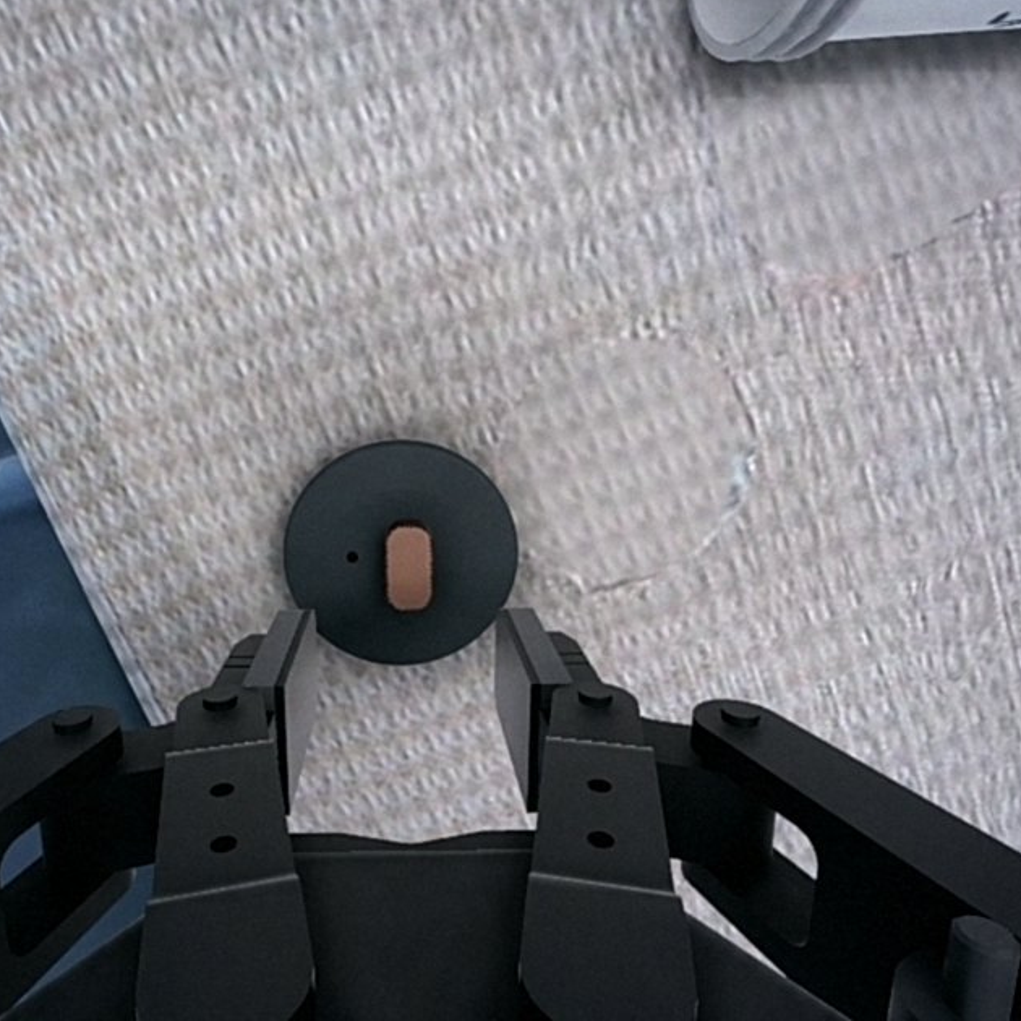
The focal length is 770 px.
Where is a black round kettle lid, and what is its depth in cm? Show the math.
Position in the image: (363, 546)
Opposite edges: (282, 552), (518, 552)
Apparent size = 518 - 282 = 236 px
Actual size ≈ 6.0 cm
Distance from the camera = focal length × actual size / apparent size = 770 × 6.0 / 236 = 19.6 cm
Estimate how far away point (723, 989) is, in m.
0.062
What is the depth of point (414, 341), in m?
0.198
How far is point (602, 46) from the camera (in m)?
0.183
